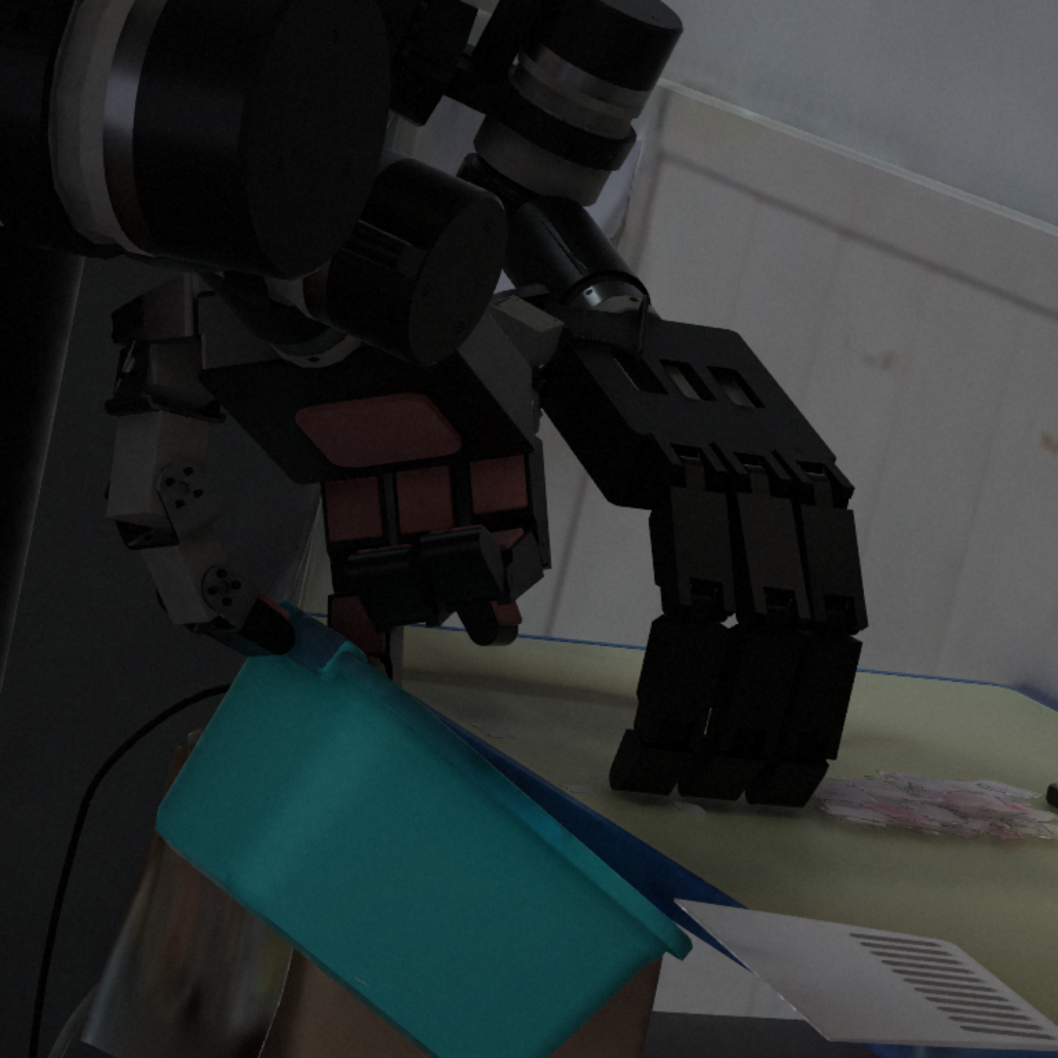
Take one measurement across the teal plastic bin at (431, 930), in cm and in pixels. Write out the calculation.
Actual size ≈ 20.5 cm
Edges: (217, 709), (593, 1015)
Apparent size = √((593 - 217)² + (1015 - 709)²) = 485 px
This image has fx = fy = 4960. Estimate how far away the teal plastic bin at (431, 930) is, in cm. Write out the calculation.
Distance from the camera = focal length · actual size / apparent size = 4960 · 20.5 / 485 = 209.6 cm
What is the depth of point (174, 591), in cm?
203.3
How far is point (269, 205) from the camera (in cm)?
148.6
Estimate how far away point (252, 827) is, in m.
2.026
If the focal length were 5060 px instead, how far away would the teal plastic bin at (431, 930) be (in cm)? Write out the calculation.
Distance from the camera = focal length · actual size / apparent size = 5060 · 20.5 / 485 = 213.9 cm
